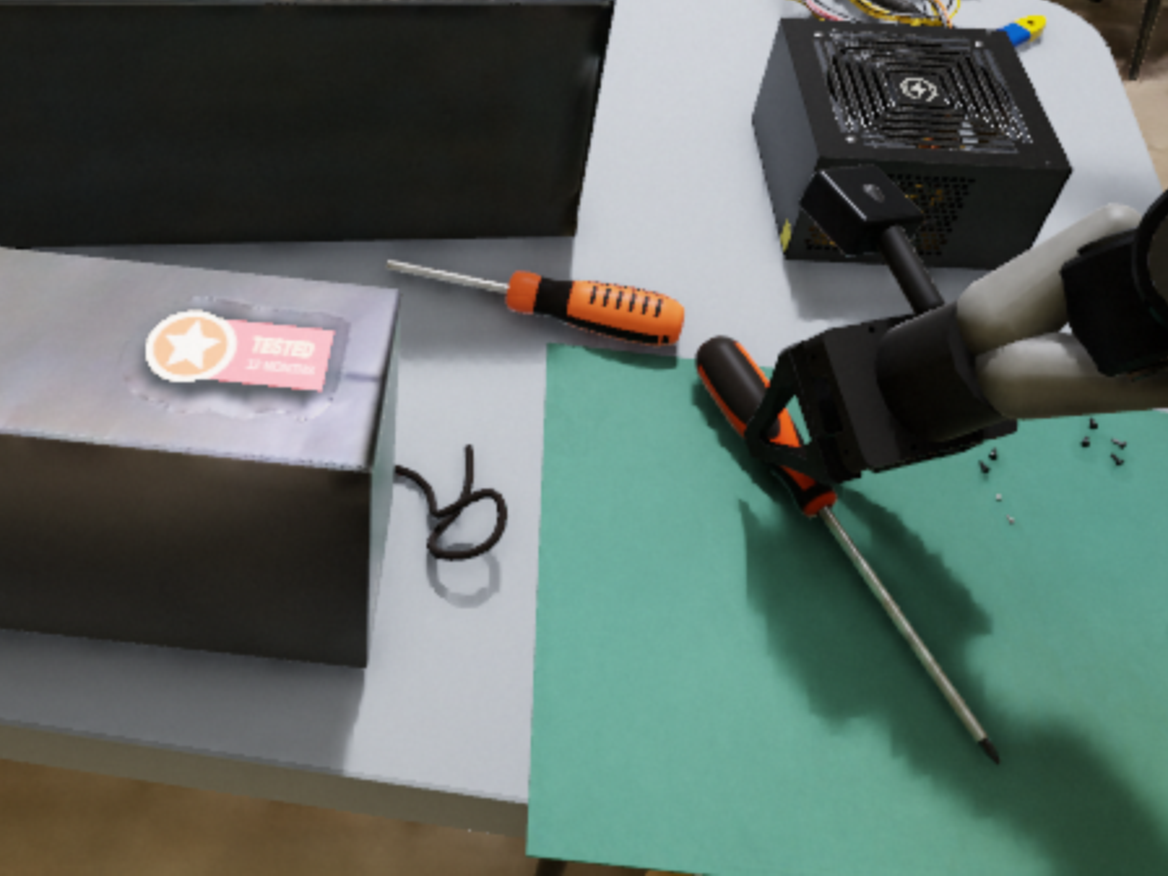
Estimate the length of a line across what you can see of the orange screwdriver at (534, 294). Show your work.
Real size ≈ 17.9 cm
Edge pixels: (386, 265), (683, 324)
Size in the image = sqrt((683 - 386)^2 + (324 - 265)^2) = 303 px
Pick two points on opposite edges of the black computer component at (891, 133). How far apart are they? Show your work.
Real size ≈ 18.1 cm
Edge pixels: (757, 137), (1055, 130)
Size in the image = sqrt((1055 - 757)^2 + (137 - 130)^2) = 298 px
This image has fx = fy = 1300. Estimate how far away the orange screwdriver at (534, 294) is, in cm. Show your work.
Distance = focal length * real size / size in the image = 1300 * 17.9 / 303 = 76.8 cm
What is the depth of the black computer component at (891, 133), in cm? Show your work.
Distance = focal length * real size / size in the image = 1300 * 18.1 / 298 = 79.0 cm
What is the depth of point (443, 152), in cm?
75.6
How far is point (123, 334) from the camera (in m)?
0.532
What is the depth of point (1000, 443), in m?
0.721
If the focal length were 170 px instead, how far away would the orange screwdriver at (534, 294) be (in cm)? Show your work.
Distance = focal length * real size / size in the image = 170 * 17.9 / 303 = 10.0 cm
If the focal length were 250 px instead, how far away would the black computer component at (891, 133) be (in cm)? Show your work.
Distance = focal length * real size / size in the image = 250 * 18.1 / 298 = 15.2 cm
